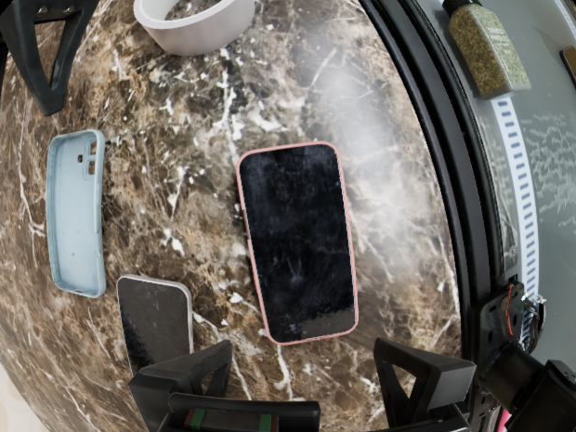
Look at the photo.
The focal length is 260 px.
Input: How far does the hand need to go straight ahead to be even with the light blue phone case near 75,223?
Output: 3.9 centimetres
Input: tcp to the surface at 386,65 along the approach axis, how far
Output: 5.3 centimetres
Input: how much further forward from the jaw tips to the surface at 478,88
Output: 4.8 centimetres
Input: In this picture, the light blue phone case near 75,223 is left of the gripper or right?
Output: left
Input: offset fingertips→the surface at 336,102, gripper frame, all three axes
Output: 2.6 centimetres to the right, 17.1 centimetres up, 5.1 centimetres forward
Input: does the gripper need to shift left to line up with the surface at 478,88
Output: no
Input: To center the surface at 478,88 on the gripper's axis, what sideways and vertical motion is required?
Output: 16.3 centimetres to the right, 20.9 centimetres up
